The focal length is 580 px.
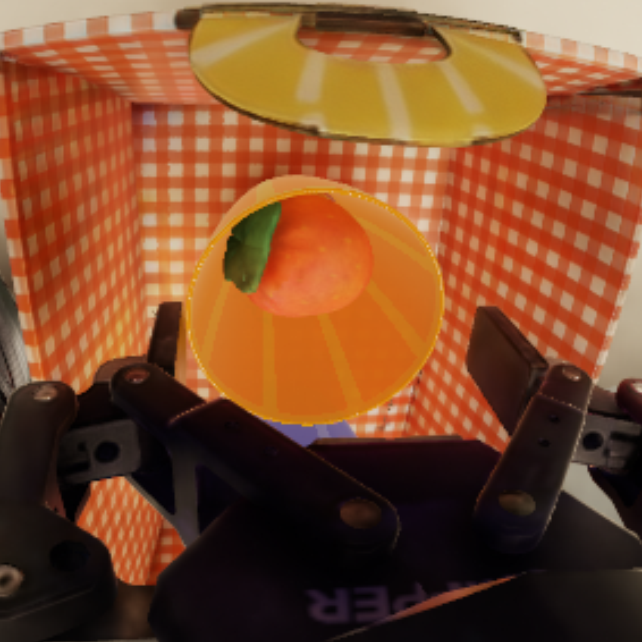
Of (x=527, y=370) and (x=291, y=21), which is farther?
(x=527, y=370)

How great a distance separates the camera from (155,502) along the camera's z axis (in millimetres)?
111

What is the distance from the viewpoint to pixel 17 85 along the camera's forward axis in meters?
0.118

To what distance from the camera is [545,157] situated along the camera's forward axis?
182 millimetres

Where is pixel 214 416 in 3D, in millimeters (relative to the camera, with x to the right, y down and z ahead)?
(-18, 16, 95)

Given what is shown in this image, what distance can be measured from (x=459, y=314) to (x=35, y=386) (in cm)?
18.1

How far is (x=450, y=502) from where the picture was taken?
3.54 inches

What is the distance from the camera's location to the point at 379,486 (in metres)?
0.093

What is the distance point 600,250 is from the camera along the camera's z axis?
0.167 metres

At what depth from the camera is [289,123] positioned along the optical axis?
102 mm

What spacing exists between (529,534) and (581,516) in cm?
1.9

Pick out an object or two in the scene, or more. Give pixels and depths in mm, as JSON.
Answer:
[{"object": "toy fruit", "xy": [298, 234], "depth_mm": 188}]

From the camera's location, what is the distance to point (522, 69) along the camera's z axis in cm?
12.3

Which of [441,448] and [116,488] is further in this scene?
[116,488]

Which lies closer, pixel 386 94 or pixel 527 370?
pixel 386 94

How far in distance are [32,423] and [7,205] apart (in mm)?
63

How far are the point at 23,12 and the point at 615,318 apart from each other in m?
0.240

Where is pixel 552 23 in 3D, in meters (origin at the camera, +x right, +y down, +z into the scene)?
(0.105, -0.131, 0.219)
